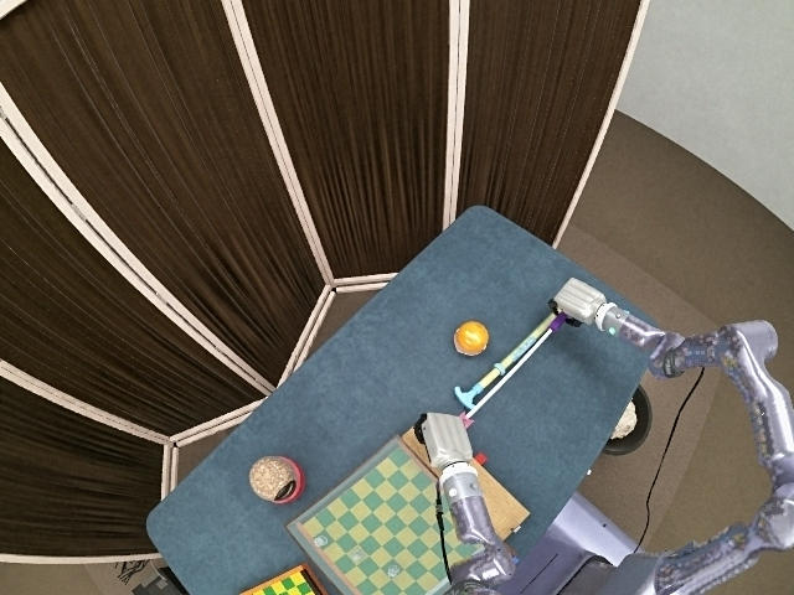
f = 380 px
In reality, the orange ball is 7.6cm wide.
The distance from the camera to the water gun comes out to 82.4cm.
